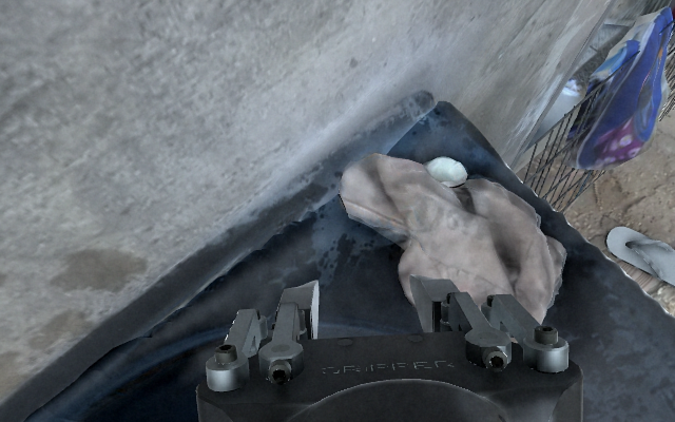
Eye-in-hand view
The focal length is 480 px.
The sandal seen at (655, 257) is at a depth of 1.221 m.
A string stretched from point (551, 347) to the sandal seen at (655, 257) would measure 1.348 m.
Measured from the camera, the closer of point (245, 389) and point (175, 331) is point (245, 389).
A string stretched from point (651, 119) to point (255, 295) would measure 0.883 m.
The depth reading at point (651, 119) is 0.897 m.
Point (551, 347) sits 0.112 m from the camera.
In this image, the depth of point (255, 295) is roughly 0.340 m.
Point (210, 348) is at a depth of 0.348 m.
